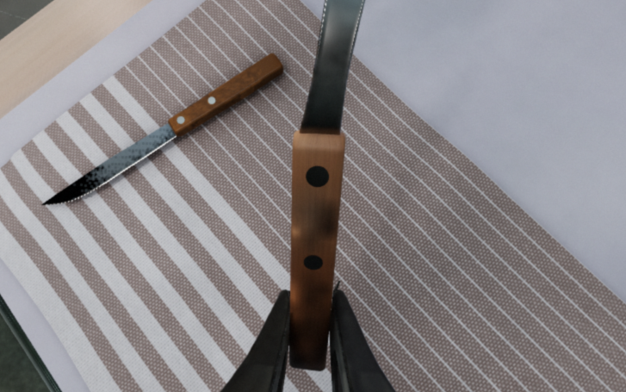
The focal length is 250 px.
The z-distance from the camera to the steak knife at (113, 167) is 0.182 m.
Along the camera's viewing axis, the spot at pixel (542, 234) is 0.176 m out.
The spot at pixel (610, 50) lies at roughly 0.196 m from the camera.
